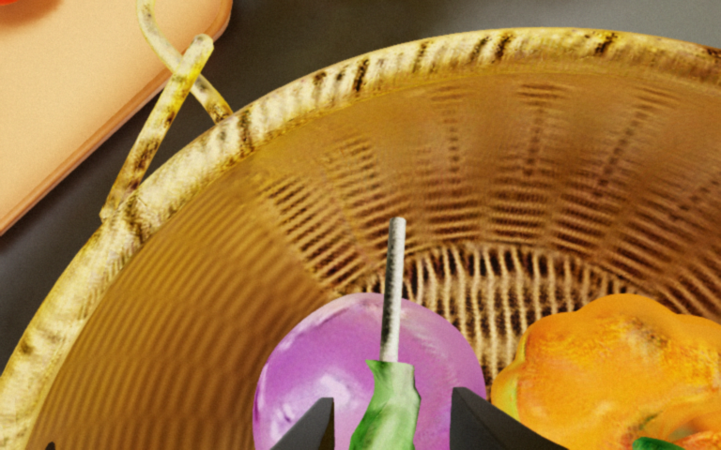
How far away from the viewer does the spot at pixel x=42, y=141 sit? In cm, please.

28 cm

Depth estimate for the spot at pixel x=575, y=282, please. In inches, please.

9 in

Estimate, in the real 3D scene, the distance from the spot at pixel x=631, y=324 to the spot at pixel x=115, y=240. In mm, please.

136 mm

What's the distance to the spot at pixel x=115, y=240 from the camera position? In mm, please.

107 mm

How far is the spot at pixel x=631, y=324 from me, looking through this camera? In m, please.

0.16 m

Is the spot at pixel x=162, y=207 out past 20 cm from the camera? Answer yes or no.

no

